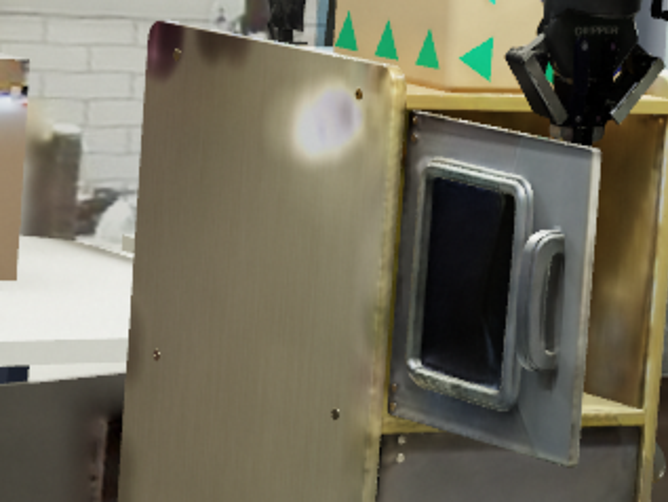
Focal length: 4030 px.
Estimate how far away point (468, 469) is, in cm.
324.1
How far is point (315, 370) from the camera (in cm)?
322.7
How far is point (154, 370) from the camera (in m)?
3.42
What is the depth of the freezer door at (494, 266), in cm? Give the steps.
Physical span ~ 23.9 cm
Opposite edges: (481, 440), (505, 128)
Span in pixels = sqrt((505 - 481)**2 + (440 - 128)**2) = 313 px
Depth = focal length * physical span / span in pixels = 4030 * 23.9 / 313 = 307.7 cm
